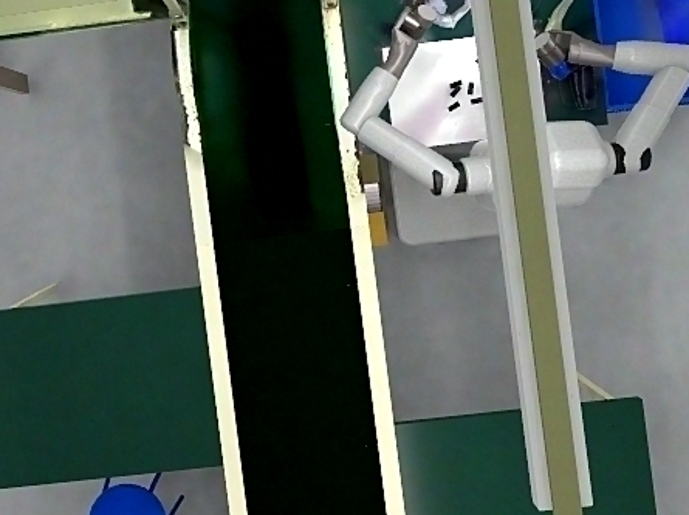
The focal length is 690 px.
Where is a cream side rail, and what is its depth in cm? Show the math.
Position in the image: (349, 167)
Opposite edges: (331, 7), (359, 227)
Span in the image = √((359 − 331)² + (227 − 7)²) = 222 px
Real span ≈ 72.7 cm
Depth = focal length × real span ÷ span in the image = 690 × 72.7 ÷ 222 = 226.0 cm
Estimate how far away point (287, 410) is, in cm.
228.6
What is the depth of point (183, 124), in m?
2.291
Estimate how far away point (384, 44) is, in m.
2.260
